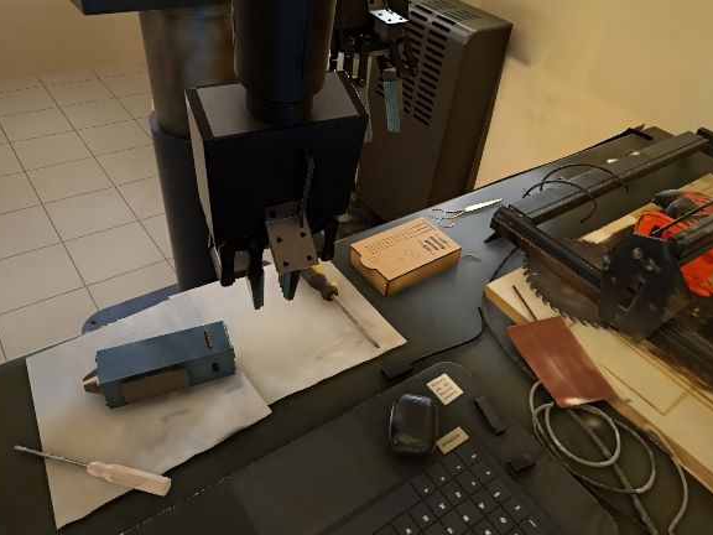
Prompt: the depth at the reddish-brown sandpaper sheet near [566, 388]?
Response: Depth: 59.4 centimetres.

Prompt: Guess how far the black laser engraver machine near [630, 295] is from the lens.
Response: That's 61.9 centimetres.

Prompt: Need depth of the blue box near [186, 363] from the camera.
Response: 54.6 centimetres or so.

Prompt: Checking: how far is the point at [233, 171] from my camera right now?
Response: Roughly 30.5 centimetres.

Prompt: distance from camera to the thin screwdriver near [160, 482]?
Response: That's 48.1 centimetres.

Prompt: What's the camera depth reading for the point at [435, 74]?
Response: I'd estimate 149.2 centimetres.

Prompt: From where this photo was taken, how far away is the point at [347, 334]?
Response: Depth: 64.7 centimetres.

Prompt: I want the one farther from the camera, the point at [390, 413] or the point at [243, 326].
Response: It would be the point at [243, 326].

